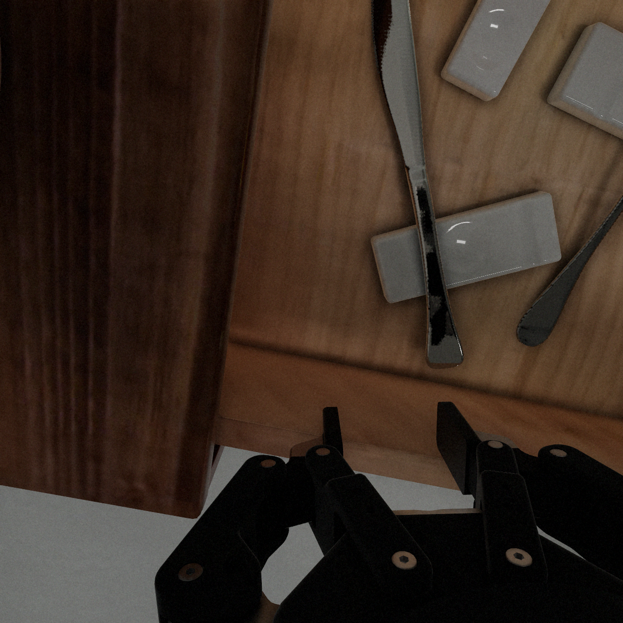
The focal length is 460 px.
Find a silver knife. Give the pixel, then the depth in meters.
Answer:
[401, 111], 0.241 meters

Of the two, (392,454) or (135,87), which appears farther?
(392,454)

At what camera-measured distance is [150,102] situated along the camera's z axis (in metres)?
0.157

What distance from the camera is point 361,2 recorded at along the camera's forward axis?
0.234 metres

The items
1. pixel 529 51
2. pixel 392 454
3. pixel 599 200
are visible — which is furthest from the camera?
pixel 599 200

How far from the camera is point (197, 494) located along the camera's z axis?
0.206 meters

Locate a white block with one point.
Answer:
(495, 228)

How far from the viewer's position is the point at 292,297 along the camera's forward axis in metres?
0.283

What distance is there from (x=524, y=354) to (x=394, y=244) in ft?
0.369

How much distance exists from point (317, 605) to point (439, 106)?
23.8 centimetres

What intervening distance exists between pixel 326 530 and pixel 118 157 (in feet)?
0.466

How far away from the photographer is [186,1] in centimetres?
14.7

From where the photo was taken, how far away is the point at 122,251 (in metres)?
0.173

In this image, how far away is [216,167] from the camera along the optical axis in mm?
162

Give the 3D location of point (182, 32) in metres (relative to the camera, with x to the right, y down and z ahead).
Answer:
(-0.042, -0.090, 0.150)

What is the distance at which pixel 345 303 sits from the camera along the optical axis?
0.283m

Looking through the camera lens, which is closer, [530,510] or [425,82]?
[530,510]

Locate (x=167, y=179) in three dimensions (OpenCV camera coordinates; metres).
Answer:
(-0.051, -0.047, 0.164)

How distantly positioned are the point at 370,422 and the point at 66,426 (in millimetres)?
140

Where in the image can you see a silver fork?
(532,330)
